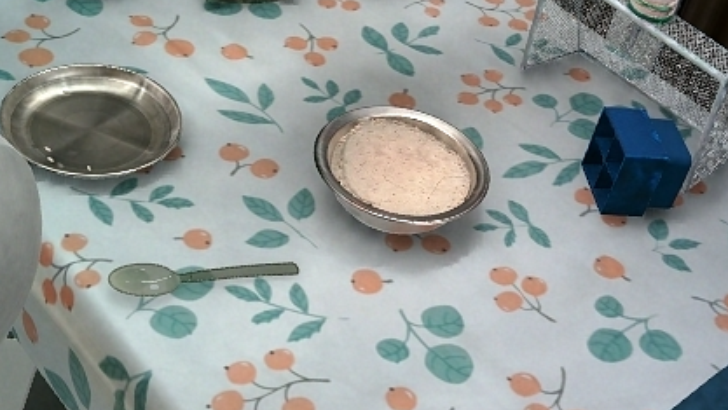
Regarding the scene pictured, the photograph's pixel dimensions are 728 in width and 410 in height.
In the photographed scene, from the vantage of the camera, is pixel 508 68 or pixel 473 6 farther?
pixel 473 6

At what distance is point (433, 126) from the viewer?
93.2 cm

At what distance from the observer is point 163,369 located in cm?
75.4

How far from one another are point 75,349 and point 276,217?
17.6 centimetres

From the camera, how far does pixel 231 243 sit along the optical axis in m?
0.849

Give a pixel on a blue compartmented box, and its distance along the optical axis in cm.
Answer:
[641, 164], 91.1 cm

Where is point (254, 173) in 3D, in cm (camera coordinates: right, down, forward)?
(-8.5, -2.4, 90.9)

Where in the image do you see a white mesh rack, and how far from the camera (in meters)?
[725,89], 0.908 meters

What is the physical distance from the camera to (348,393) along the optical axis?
76.6cm

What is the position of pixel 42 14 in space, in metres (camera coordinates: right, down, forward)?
(-0.276, -0.164, 1.011)

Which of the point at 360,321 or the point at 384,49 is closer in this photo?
the point at 360,321

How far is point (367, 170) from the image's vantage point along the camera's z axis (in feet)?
2.947

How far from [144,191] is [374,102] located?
230 millimetres

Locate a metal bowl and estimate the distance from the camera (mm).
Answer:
(446, 131), 929 mm

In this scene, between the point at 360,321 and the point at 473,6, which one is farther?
the point at 473,6

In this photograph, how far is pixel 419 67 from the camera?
1.055 metres

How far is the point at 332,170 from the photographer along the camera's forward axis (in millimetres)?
893

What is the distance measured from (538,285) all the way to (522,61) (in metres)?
0.274

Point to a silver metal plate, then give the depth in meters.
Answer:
(121,126), 0.920 meters

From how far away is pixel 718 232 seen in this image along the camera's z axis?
0.953m

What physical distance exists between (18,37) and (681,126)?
583mm
